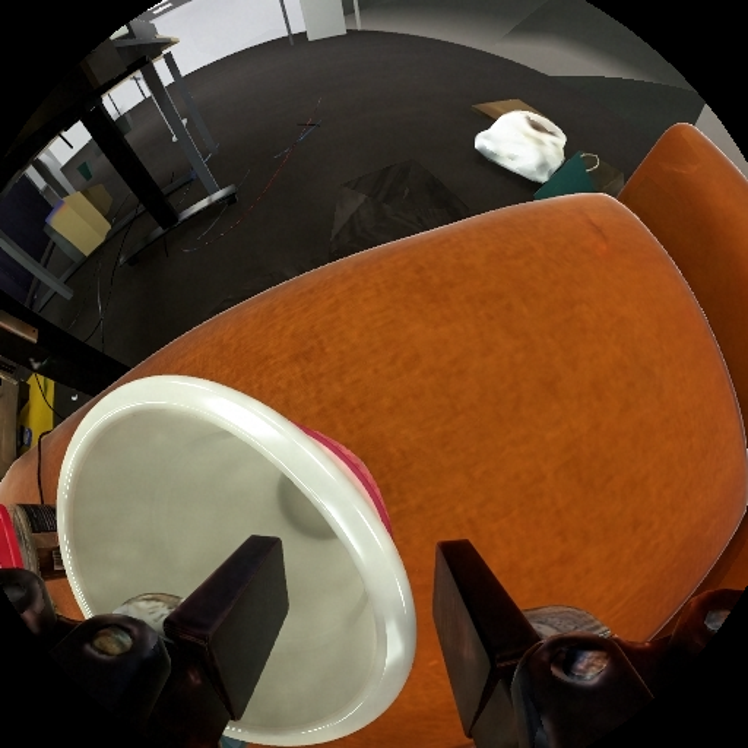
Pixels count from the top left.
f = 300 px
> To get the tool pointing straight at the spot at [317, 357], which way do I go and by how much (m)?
left: 0.038m; up: 0.079m
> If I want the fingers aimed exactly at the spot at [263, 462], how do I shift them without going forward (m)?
left: 0.052m; up: 0.012m
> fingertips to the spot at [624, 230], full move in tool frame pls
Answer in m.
right: 0.304m; up: 0.240m; forward: 0.149m
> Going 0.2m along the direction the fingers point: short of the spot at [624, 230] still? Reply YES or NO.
NO
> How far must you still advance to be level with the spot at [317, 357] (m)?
0.154m
